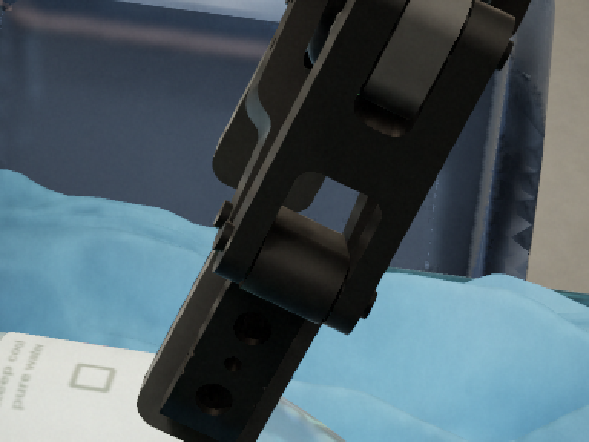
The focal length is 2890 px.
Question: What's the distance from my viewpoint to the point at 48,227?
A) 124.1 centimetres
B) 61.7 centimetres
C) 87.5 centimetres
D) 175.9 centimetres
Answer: C

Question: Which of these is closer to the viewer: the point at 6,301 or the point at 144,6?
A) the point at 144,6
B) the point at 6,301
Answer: B

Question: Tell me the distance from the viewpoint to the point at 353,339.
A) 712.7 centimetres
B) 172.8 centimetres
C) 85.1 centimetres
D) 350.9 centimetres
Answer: C

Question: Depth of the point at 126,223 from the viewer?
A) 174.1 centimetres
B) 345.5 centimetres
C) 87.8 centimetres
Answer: C

